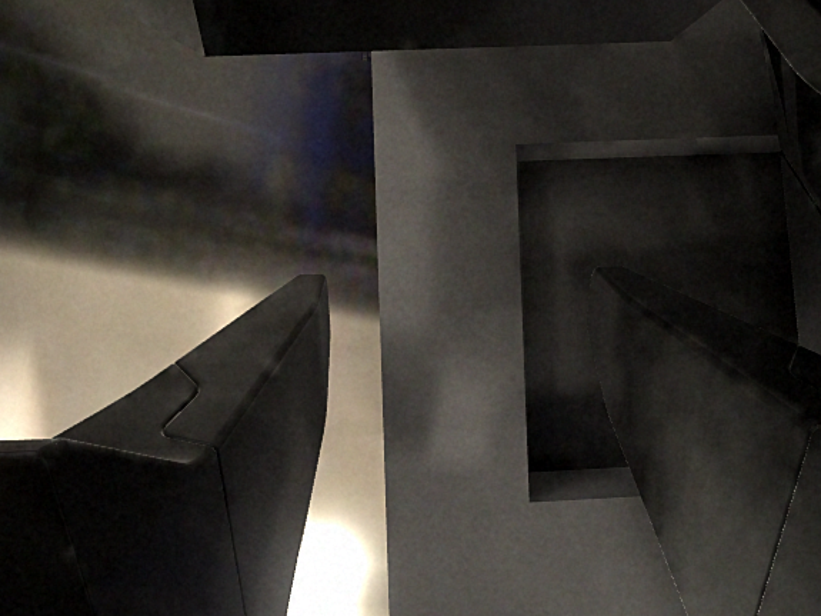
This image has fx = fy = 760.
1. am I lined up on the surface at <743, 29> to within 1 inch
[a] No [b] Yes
[a] No
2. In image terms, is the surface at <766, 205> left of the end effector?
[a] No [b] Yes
[a] No
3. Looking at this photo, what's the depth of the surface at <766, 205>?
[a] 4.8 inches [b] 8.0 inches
[a] 4.8 inches
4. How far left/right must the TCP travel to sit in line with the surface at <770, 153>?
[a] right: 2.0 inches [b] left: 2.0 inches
[a] right: 2.0 inches
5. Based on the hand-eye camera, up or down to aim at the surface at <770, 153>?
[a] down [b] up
[b] up
